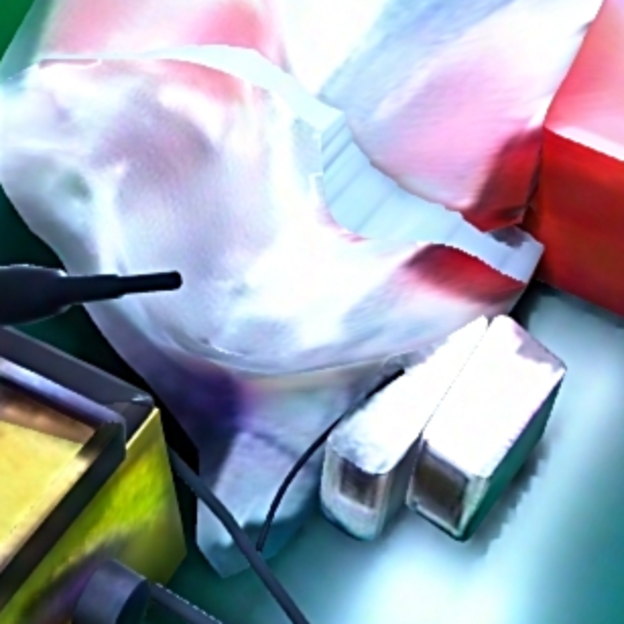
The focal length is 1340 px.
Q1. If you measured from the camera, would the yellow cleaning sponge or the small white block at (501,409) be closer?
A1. yellow cleaning sponge

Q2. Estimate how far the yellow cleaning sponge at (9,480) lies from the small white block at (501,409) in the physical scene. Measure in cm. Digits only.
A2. 19.6

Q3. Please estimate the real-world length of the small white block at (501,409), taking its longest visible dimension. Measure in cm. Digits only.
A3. 8.4

